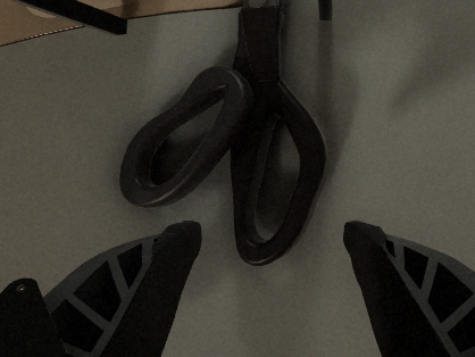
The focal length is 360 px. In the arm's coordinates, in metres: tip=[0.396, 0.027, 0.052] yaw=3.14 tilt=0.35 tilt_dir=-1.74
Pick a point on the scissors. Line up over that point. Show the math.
Scissors: at (248, 116)
Spot straight below the gripper: (261, 227)
Error right in the image ≈ -0.005 m
Error up in the image ≈ 0.048 m
Image right, in the arm's axes = (cos(yaw), sin(yaw)) = (cos(3.14), sin(3.14)) = (-1.000, 0.002)
Image up, in the arm's axes = (-sin(yaw), cos(yaw)) = (-0.002, -1.000)
Move = error right * image right + error up * image up = -0.005 * (-1.000, 0.002) + 0.048 * (-0.002, -1.000) = (0.005, -0.048) m
Target = tip + move = (0.396, 0.027) + (0.005, -0.048) = (0.401, -0.021) m
Length of the move = sqrt(0.005^2 + (-0.048)^2) = 0.048 m
Lined up already (within 0.02 m)? 0.048 >= 0.02, so no
